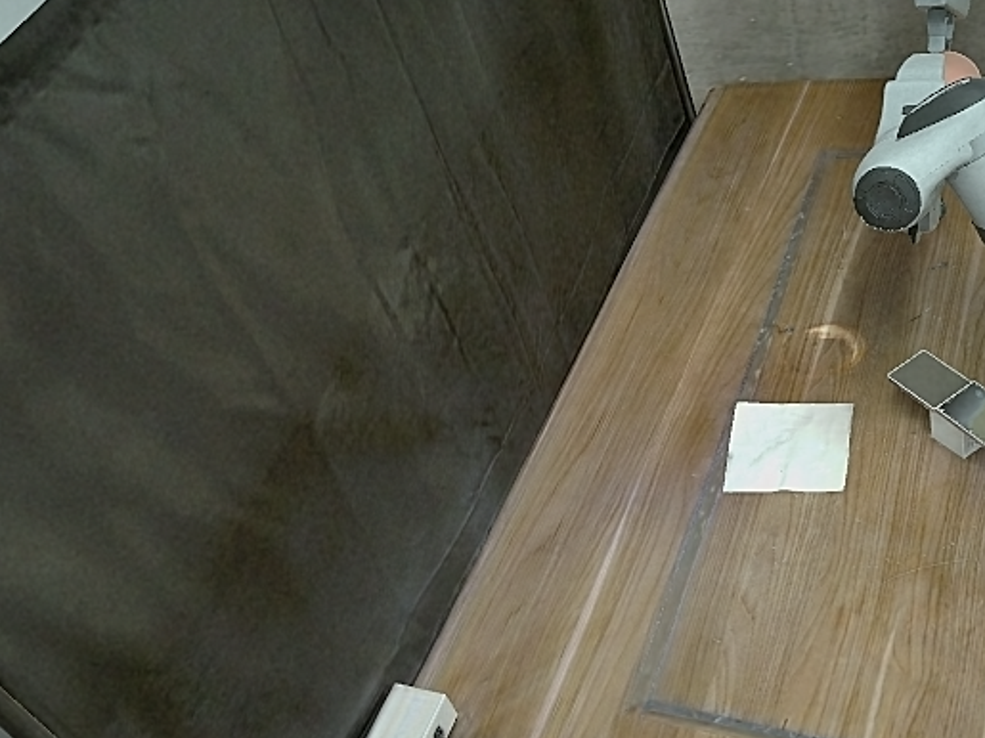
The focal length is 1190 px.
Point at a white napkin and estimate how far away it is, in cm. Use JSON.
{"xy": [808, 444], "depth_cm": 150.4}
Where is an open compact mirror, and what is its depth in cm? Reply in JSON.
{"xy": [955, 406], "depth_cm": 140.1}
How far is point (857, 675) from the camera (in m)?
1.262
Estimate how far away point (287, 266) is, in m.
1.124
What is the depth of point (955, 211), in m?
1.745
